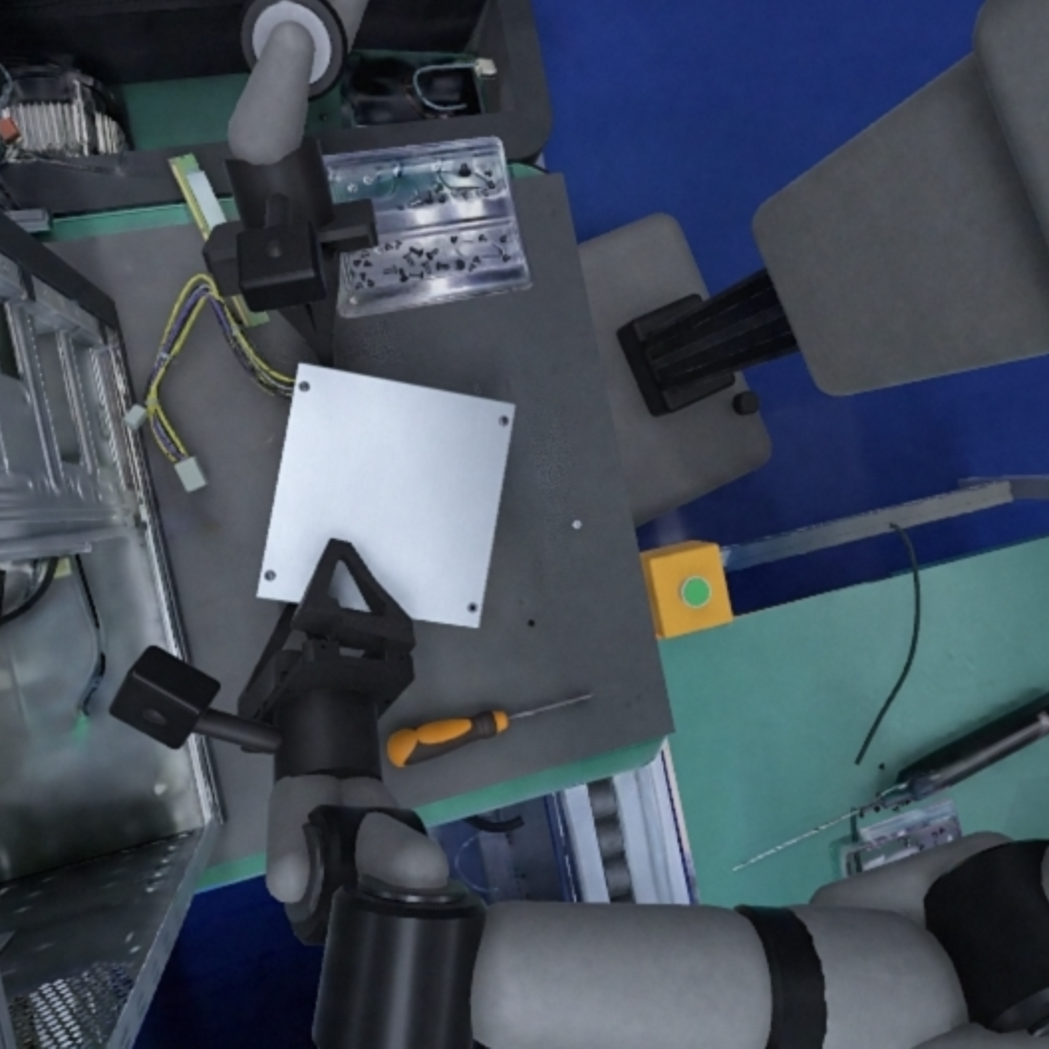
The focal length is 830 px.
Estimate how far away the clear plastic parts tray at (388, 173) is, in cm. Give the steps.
True size ≈ 11.6 cm
Opposite edges: (417, 145), (435, 303)
Size in the image = √((435 - 417)² + (303 - 145)²) = 159 px
Depth = focal length · true size / size in the image = 830 · 11.6 / 159 = 60.6 cm
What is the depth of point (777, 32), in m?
1.65
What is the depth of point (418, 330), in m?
0.62
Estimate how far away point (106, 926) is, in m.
0.46
